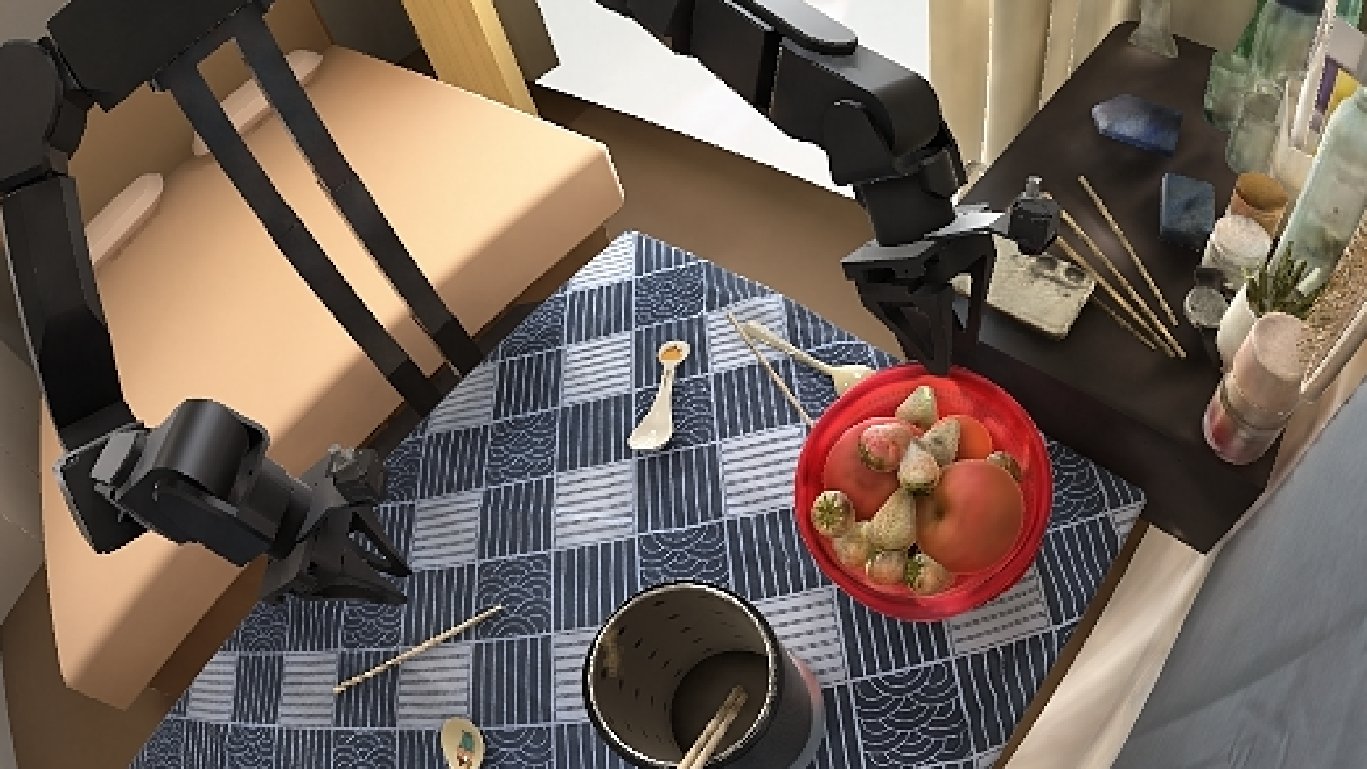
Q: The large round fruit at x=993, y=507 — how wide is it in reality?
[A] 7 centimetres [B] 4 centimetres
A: [A] 7 centimetres
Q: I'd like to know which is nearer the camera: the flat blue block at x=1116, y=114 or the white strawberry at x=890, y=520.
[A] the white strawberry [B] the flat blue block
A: [A] the white strawberry
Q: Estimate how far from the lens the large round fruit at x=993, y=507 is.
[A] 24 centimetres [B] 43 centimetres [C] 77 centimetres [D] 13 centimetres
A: [B] 43 centimetres
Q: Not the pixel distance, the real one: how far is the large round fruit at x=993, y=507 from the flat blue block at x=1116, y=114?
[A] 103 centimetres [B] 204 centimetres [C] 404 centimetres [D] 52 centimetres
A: [D] 52 centimetres
